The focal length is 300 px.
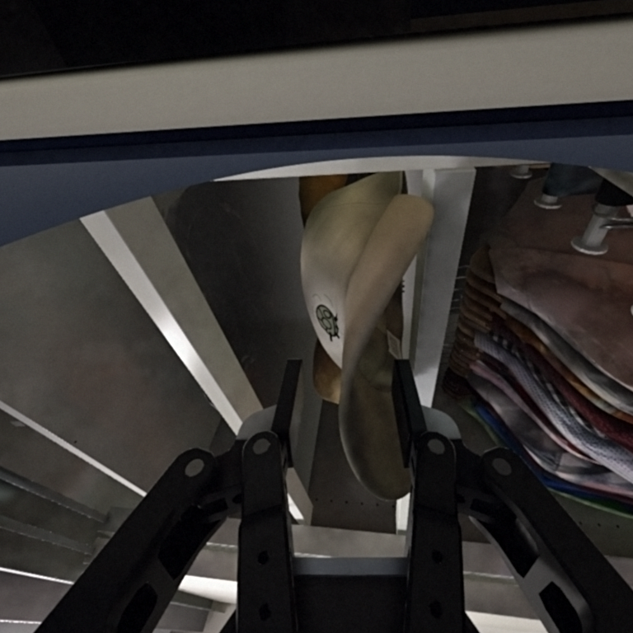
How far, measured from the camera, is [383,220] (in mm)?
166

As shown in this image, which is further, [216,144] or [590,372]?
[590,372]

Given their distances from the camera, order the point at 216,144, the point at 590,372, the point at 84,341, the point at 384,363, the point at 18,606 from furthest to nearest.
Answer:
1. the point at 18,606
2. the point at 84,341
3. the point at 590,372
4. the point at 384,363
5. the point at 216,144

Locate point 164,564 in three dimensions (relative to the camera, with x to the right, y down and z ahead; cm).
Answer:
(-4.2, 6.9, 10.4)

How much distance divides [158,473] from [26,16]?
2.994 ft

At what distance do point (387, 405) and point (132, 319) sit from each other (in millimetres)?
503

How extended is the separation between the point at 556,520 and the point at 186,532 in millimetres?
108

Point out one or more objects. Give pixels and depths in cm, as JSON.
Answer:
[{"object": "beige cap", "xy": [367, 325], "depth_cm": 9.9}]

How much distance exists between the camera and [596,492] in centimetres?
48.7

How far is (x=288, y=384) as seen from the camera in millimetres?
129

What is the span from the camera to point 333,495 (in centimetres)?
69.4

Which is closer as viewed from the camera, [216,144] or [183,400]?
[216,144]

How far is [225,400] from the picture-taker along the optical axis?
1.026 ft

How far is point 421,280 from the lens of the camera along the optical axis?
17.2 cm

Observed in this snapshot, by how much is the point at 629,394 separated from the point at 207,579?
71.8 cm

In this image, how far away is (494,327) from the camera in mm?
488

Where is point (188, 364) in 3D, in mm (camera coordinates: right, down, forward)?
(-102, 34, 274)

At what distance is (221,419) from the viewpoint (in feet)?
2.839
